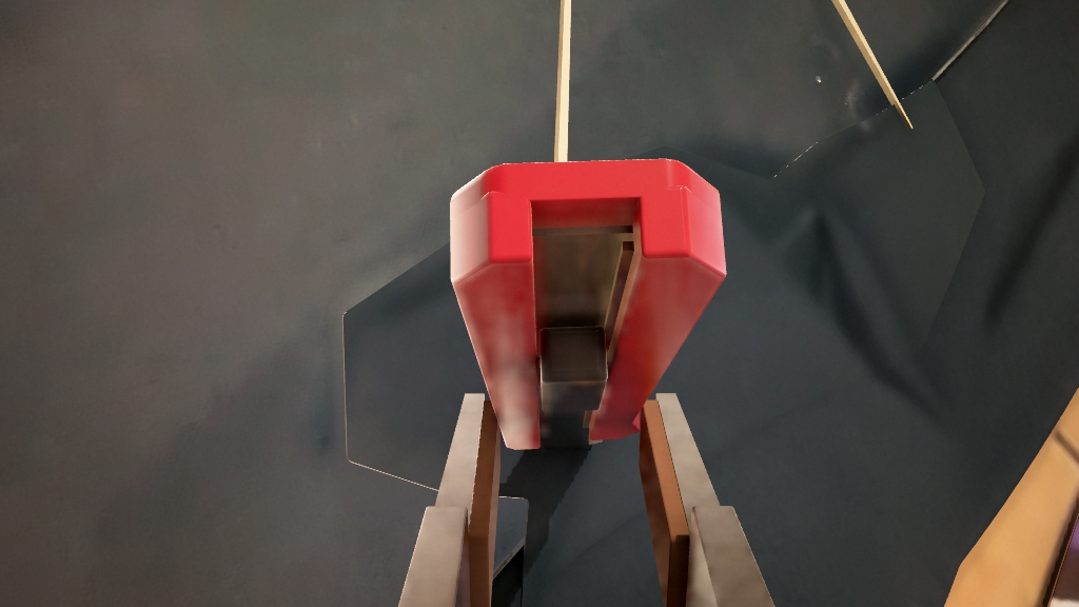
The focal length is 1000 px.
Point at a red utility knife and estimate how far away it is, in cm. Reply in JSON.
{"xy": [604, 241], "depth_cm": 10.7}
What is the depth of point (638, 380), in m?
0.15
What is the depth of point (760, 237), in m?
0.31
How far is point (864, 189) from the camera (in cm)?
33.6
